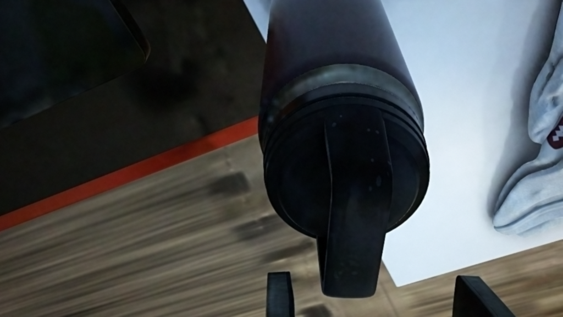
For point 424,305 versus point 254,175, the deeper object is point 424,305.
Looking through the camera, point 242,295 is about 1.73m away.
Depth comparison of point 515,78 and point 92,291: the farther is point 92,291.
